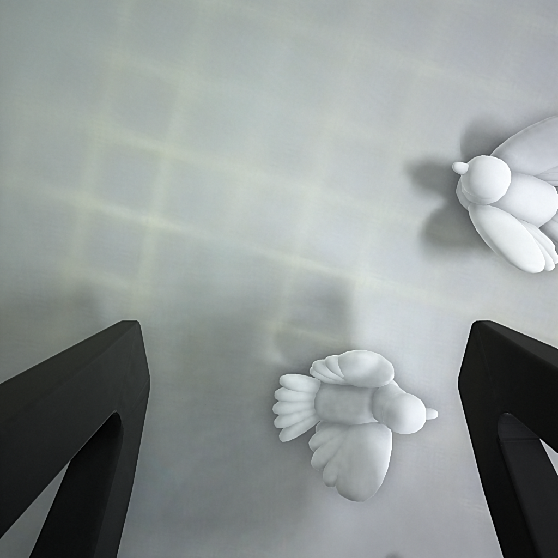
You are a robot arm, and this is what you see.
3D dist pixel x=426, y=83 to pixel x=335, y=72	2.0 cm
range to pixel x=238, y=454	11.5 cm
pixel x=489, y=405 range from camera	7.1 cm
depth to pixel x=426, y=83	10.4 cm
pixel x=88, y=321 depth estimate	10.9 cm
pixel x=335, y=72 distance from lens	10.4 cm
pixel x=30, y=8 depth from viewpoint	10.1 cm
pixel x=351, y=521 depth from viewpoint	11.7 cm
